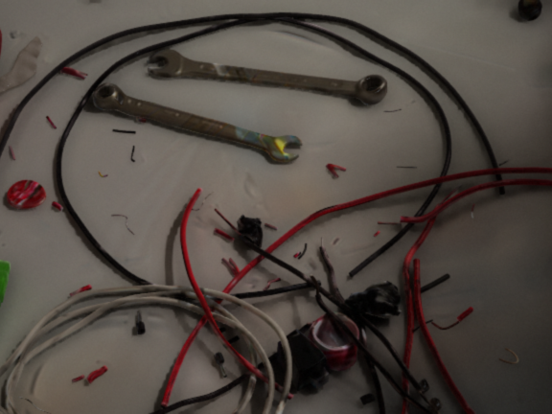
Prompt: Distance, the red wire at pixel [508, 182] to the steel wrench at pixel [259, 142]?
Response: 0.5 ft

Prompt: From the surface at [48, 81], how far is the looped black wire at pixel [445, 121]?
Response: 0.8 ft

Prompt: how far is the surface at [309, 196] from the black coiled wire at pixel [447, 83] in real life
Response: 0.4 ft

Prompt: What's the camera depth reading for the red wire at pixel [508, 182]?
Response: 5.1 ft

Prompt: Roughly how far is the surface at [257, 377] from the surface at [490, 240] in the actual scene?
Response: 0.5 ft

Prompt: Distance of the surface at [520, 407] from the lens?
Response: 4.7 ft

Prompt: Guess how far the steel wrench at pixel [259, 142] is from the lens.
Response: 5.2 ft

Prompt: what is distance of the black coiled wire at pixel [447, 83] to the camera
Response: 5.3 ft

